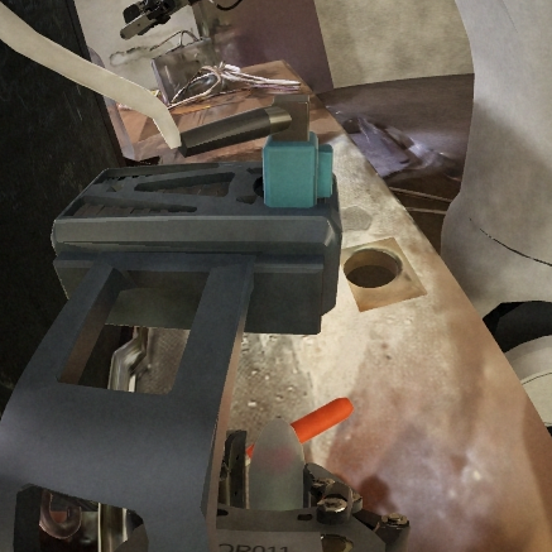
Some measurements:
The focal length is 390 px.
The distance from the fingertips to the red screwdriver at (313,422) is 5.2 centimeters.
